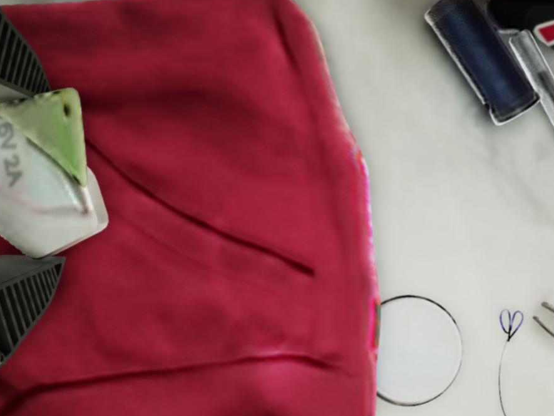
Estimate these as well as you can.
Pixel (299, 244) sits 201 millimeters from the camera.
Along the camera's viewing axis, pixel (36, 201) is 165 millimeters out.
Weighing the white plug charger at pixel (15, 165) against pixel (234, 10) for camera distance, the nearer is the white plug charger at pixel (15, 165).
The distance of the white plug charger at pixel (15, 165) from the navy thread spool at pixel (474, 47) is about 189 millimeters.
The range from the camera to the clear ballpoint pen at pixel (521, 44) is 239 millimeters.
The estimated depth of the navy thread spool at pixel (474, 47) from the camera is 225 millimeters.
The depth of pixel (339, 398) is 198 millimeters.
